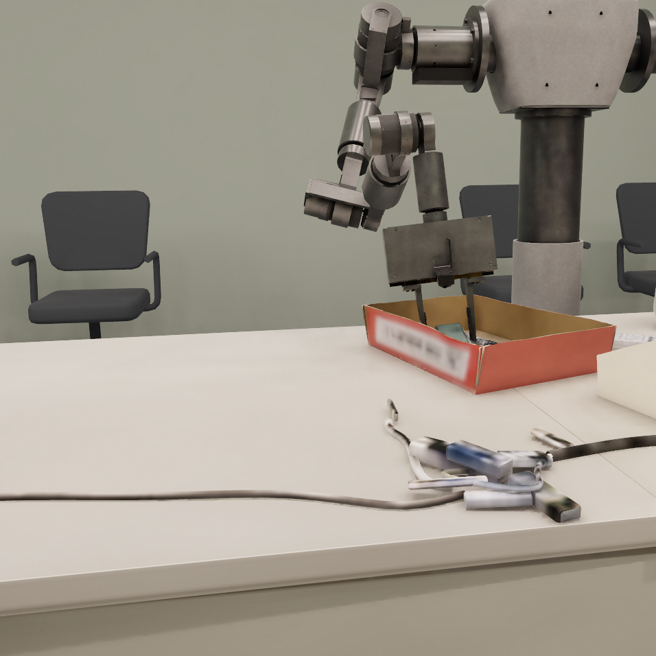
please estimate depth for point (x=558, y=247)
(in m) Roughly is fine. -> 1.6 metres.
In this picture, how far from the camera is point (x=510, y=101)? (in m) Roughly is fine. -> 1.6 metres.
Where along the depth axis is point (x=499, y=55), counting from the camera? (in m) Roughly is fine. -> 1.6 metres.
